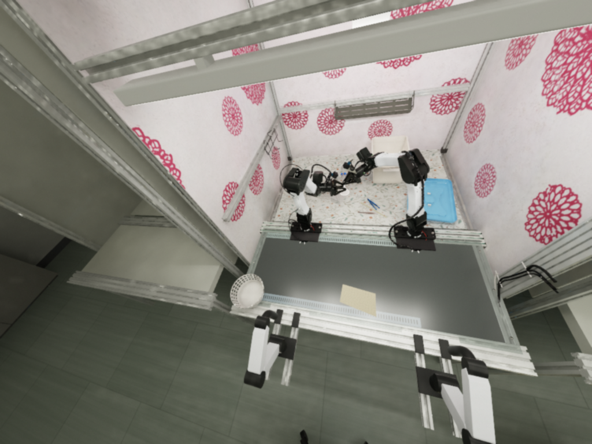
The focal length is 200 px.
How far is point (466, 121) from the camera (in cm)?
120.0
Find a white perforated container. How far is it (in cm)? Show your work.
Position in the image: (251, 295)
Edges: (230, 291), (264, 291)
Apparent span = 264 - 230 = 34 px
Physical span ≈ 18.4 cm
Depth = focal length × physical span / apparent span = 200 × 18.4 / 34 = 108.2 cm
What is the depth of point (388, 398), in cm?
126.5
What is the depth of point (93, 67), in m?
0.44
